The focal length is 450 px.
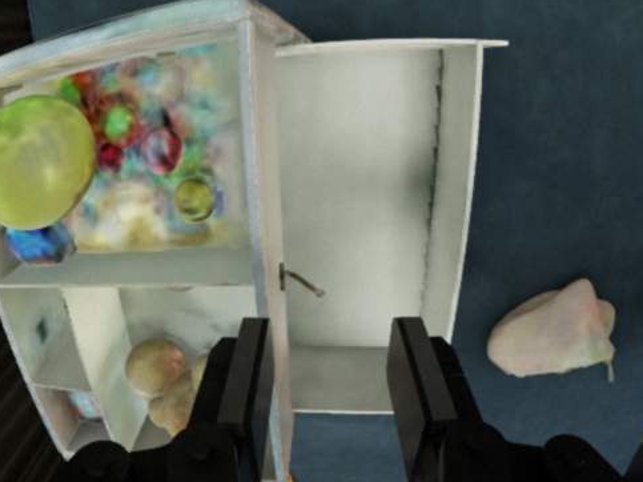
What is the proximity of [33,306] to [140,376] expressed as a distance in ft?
0.21

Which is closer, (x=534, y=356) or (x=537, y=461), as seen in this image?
(x=537, y=461)

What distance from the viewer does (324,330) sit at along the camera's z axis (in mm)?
286

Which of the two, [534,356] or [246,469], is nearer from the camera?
[246,469]

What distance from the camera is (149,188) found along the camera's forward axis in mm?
163

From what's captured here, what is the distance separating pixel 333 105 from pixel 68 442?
235mm

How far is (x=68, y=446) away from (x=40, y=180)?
0.546 ft

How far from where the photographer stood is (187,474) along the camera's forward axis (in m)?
0.06

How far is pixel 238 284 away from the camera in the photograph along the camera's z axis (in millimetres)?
148

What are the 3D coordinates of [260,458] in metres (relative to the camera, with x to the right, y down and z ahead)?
(-0.013, 0.046, 0.087)

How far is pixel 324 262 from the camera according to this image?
0.874 feet

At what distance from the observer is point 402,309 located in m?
0.28

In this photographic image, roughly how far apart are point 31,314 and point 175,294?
0.07 meters

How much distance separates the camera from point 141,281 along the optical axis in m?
0.15

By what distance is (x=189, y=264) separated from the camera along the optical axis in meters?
0.16

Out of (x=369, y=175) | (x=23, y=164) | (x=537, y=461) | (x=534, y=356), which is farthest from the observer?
(x=534, y=356)

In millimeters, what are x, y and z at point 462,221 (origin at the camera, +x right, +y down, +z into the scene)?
(61, -9, 187)
